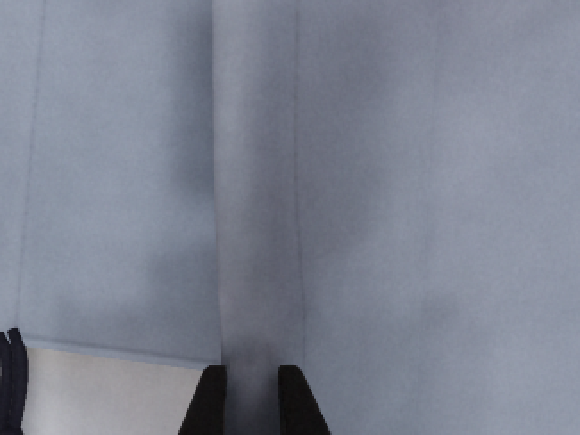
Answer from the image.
Q1. Give the depth of the spot at (43, 295) relative to the camera. Report lengths in millimetres. Answer in JSON.
A1. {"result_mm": 178}

Q2. Report the point-to-point distance between the spot at (522, 348) and the spot at (488, 303). Report lengths in millimetres. Answer in JSON.
A2. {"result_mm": 18}

Q3. How far is the spot at (434, 79) from me, looking through this camera, in millimetres? Answer in JSON.
A3. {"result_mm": 147}

